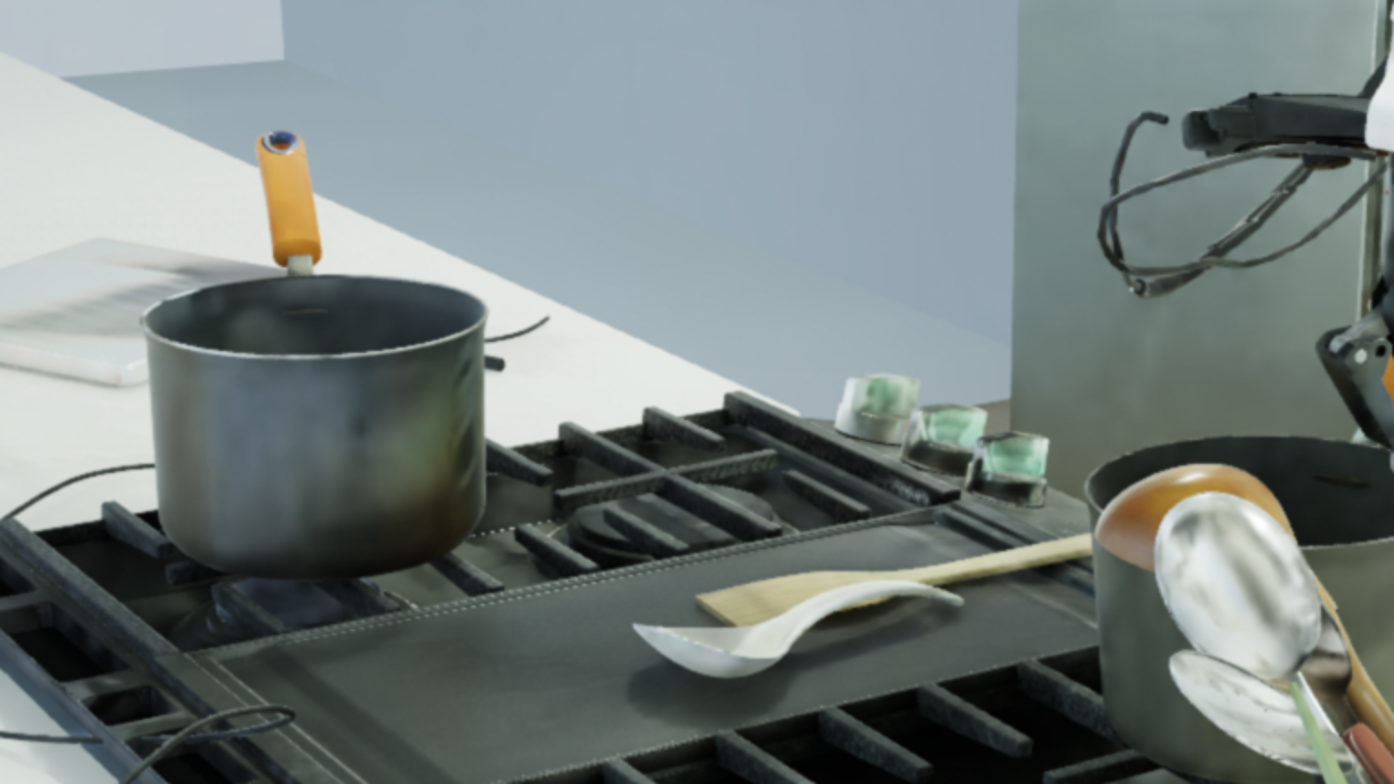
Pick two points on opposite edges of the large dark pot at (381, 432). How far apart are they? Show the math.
Actual size: about 17.7 cm
Edge pixels: (147, 353), (483, 360)
Size in the image = sqrt((483 - 147)^2 + (360 - 353)^2) = 336 px
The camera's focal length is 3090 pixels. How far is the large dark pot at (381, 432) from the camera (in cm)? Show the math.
Distance = focal length * actual size / size in the image = 3090 * 17.7 / 336 = 162.8 cm
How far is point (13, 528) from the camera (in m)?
1.736
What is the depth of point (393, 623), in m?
1.609
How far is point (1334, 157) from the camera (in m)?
1.405
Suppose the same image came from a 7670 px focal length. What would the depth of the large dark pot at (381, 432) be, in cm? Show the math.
Distance = focal length * actual size / size in the image = 7670 * 17.7 / 336 = 404.0 cm
